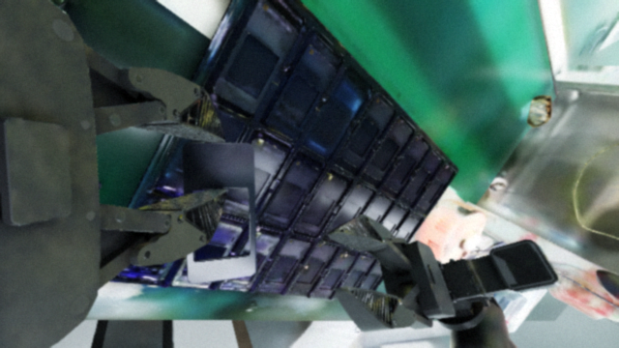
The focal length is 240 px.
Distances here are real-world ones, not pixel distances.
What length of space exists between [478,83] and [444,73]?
0.407ft

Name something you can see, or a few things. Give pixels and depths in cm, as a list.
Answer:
- black tray grid [355, 90]: 34.5 cm

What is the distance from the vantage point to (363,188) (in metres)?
0.430

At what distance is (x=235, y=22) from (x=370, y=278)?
567 mm

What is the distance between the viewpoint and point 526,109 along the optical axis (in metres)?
0.674

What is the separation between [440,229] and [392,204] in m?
0.201

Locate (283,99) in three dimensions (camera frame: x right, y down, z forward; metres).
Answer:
(-0.032, -0.093, 0.301)

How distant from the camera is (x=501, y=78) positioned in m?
0.558

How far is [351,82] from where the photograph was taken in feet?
1.106

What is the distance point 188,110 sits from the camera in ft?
0.425

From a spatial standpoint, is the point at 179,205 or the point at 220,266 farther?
the point at 220,266

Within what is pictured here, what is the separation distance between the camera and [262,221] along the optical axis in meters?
0.355

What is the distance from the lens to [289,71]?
290 millimetres

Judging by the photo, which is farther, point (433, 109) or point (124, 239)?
point (433, 109)

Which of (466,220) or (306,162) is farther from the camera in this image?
(466,220)

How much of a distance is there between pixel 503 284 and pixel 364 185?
0.727 ft

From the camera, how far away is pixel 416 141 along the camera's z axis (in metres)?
0.448

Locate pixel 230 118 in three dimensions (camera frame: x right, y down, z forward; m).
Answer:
(-0.091, -0.064, 0.280)
